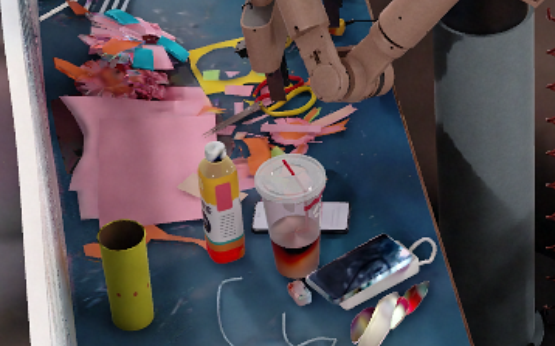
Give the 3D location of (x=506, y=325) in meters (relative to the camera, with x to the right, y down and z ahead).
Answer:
(0.429, 0.285, 4.565)

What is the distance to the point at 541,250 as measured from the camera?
16.180 ft

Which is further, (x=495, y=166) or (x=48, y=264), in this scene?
(x=495, y=166)

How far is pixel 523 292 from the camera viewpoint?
454.1 cm

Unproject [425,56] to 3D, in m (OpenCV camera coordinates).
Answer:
(0.334, -0.262, 5.465)

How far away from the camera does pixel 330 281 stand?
374.6 centimetres

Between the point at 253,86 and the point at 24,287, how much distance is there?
610 millimetres

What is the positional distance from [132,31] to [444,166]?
24.18 inches

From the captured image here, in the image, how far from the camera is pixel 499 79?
4.194 metres

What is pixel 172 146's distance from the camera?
13.417 ft

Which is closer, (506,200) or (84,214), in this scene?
(84,214)

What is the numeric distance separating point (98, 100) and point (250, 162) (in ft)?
1.023

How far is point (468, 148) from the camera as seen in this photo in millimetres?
4295

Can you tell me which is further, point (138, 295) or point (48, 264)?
point (138, 295)

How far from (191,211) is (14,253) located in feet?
0.970

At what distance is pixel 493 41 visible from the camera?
4.139 m

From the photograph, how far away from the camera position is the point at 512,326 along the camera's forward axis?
180.09 inches
